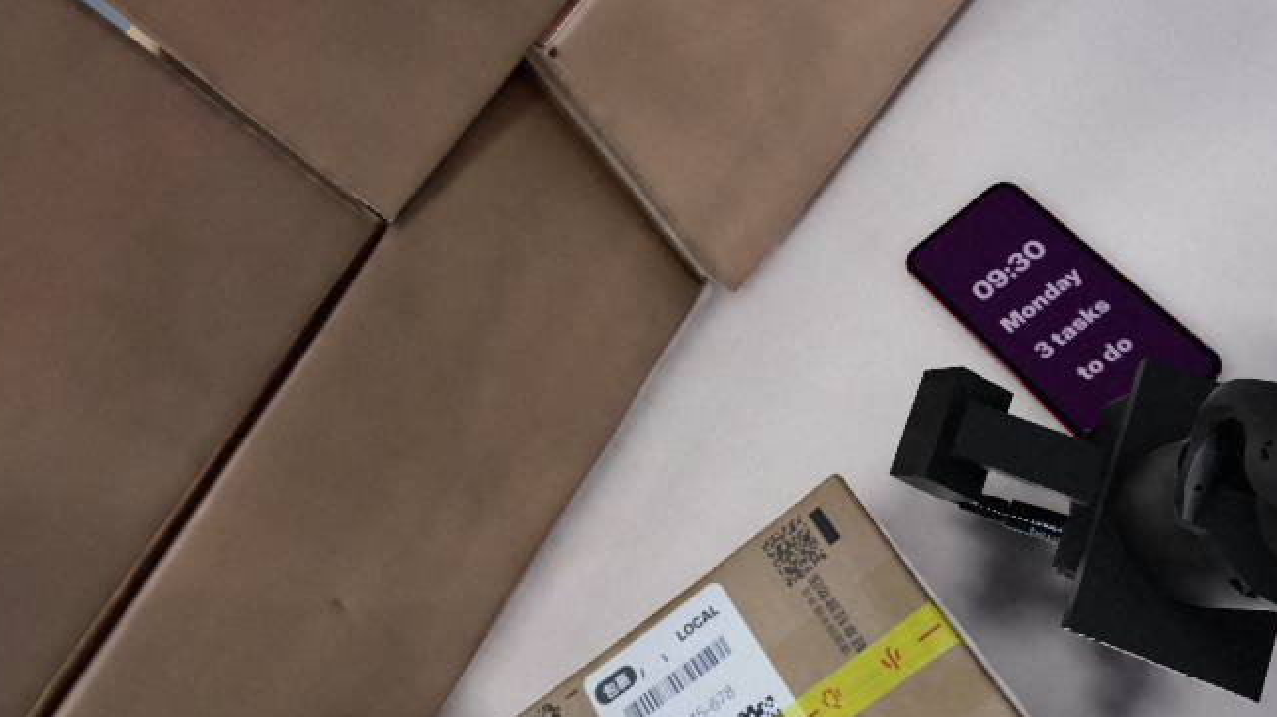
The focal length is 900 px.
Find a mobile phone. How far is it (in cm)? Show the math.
Position in the image: (971, 273)
Opposite edges: (1006, 373), (1112, 266)
Apparent size = sqrt((1112 - 1006)**2 + (373 - 266)**2) = 151 px
Physical size ~ 7.7 cm
Distance = focal length * physical size / apparent size = 900 * 7.7 / 151 = 45.9 cm
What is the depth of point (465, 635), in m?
0.523
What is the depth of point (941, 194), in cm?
52.9
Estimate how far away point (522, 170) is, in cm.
39.7
